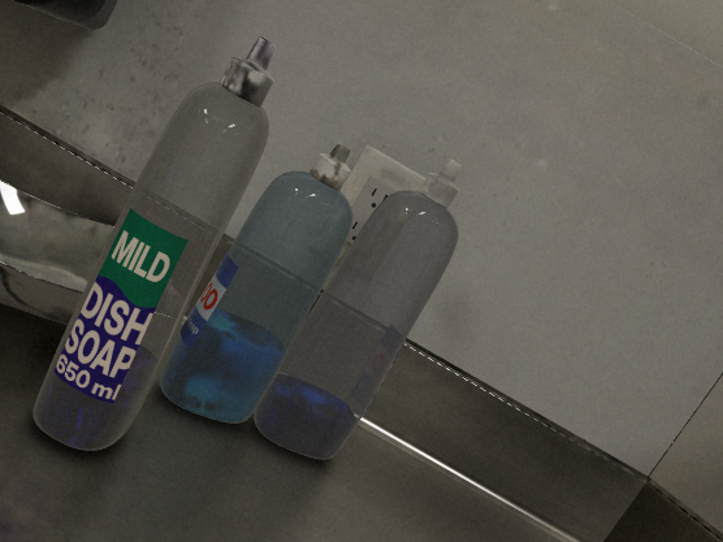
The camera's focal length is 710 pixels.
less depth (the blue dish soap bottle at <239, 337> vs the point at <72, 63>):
The blue dish soap bottle at <239, 337>
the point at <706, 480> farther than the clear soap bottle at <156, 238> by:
28.6 cm
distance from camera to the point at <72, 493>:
39.2 cm
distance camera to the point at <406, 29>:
65.6 cm
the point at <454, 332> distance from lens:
70.2 cm
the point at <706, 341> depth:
69.0 cm
